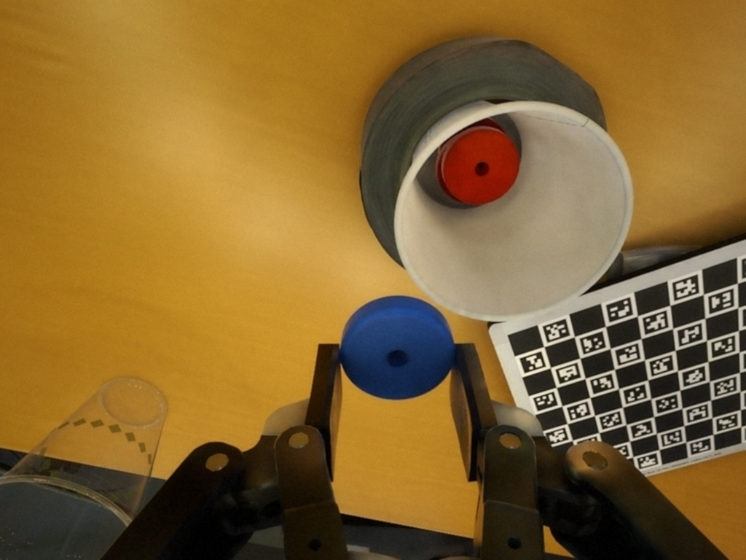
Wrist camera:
Q: Any idea how wide the blue disc at x=395, y=359 is? Round it.
A: about 4 cm
Q: How far would I have to move to get from the blue disc at x=395, y=359 to the red token at x=501, y=148 in a straight line? Round it.
A: about 13 cm
Q: For this photo, is the red token at x=501, y=148 or the blue disc at x=395, y=359 closer to the camera?
A: the blue disc
Q: Could you tell me the width of the red token at x=501, y=148? Round it.
A: about 4 cm
